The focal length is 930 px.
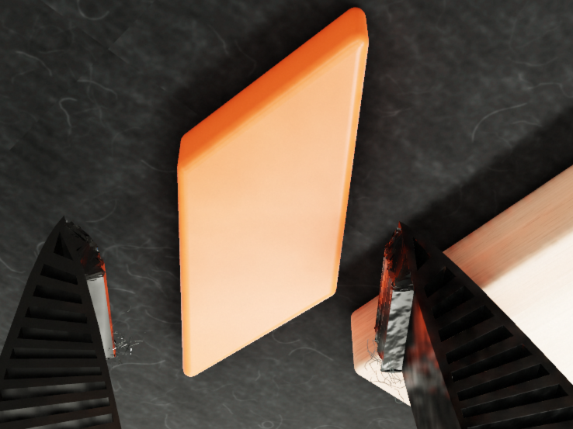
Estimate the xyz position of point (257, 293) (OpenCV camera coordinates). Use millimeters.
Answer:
(-5, 13, 149)

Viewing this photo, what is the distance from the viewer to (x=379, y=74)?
13.0 centimetres

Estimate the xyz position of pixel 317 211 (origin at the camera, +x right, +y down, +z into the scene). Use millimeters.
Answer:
(5, 0, 137)

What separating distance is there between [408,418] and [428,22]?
90mm

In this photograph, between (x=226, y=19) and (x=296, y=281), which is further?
(x=296, y=281)

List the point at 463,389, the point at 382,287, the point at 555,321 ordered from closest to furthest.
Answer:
the point at 463,389
the point at 382,287
the point at 555,321

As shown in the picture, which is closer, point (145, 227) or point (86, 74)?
point (86, 74)

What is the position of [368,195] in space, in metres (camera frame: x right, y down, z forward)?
(0.013, -0.003, 0.146)

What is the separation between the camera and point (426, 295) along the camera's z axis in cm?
12.8

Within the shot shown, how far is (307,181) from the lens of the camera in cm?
13.3

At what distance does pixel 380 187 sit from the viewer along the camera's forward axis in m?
0.145

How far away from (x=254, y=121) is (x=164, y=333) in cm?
5.8

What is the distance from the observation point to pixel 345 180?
0.435 feet

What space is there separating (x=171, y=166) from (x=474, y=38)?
4.9 cm

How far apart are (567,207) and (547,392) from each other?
3.3cm

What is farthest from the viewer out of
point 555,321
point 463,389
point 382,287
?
point 555,321

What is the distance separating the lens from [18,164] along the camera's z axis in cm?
14.2

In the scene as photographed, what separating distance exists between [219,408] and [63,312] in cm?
7.0

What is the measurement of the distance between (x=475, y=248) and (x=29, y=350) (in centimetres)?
7.0

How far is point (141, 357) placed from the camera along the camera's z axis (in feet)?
0.569

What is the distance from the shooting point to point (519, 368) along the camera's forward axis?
0.116 meters

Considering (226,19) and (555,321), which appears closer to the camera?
(226,19)

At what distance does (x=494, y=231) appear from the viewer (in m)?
0.146
